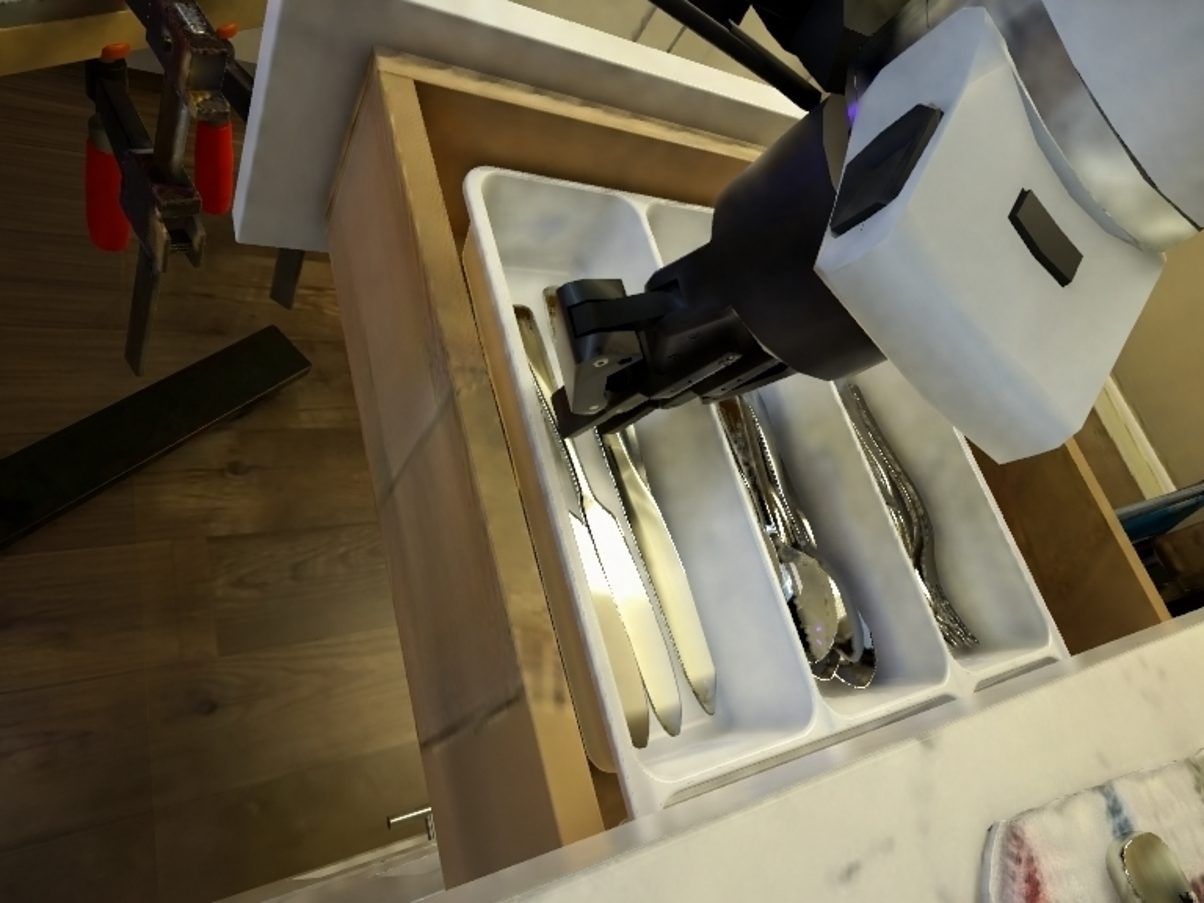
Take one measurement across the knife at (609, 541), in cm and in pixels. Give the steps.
Actual size: about 21.6 cm
Edges: (521, 304), (680, 732)
Size in pixels = sqrt((680 - 521)^2 + (732 - 304)^2) = 457 px
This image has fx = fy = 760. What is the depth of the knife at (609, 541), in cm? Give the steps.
Depth = focal length * actual size / size in pixels = 760 * 21.6 / 457 = 35.9 cm
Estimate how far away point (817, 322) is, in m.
0.21
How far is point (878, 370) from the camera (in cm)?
48.6
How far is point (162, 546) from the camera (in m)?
0.94
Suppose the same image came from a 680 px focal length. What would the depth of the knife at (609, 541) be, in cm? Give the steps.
Depth = focal length * actual size / size in pixels = 680 * 21.6 / 457 = 32.1 cm
